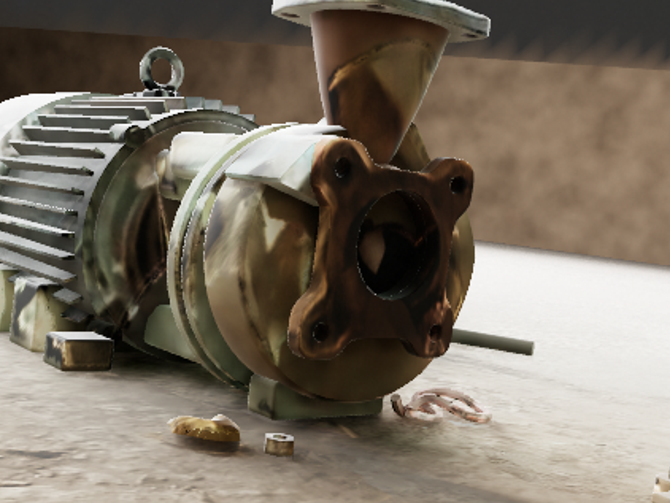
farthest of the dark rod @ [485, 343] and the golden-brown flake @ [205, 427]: dark rod
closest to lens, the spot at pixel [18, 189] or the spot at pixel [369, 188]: spot at pixel [369, 188]
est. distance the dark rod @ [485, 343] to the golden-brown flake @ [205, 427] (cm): 77
